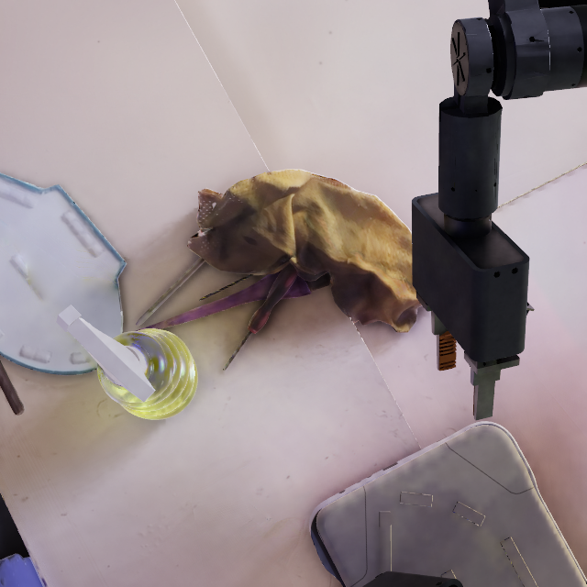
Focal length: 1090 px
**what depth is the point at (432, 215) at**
895 mm

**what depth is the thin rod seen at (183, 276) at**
1053 mm

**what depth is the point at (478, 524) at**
991 mm

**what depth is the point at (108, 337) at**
860 mm

